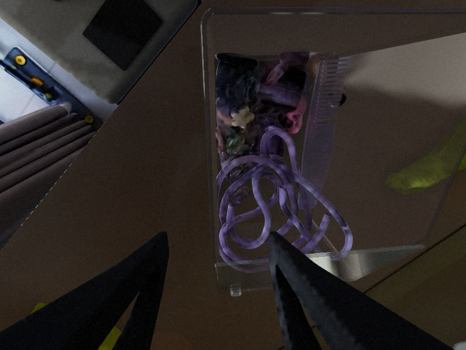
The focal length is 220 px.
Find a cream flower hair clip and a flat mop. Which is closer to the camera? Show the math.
Cream flower hair clip: at (242, 115), depth ≈ 17.5 cm
Flat mop: at (31, 77), depth ≈ 86.4 cm
Depths: 17.5 < 86.4
Answer: cream flower hair clip
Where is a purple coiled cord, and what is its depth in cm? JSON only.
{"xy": [283, 173], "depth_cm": 18.4}
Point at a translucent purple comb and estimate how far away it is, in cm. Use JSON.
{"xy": [321, 156], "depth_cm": 20.0}
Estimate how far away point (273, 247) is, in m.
0.100
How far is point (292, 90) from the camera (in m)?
0.186
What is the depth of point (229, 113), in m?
0.183
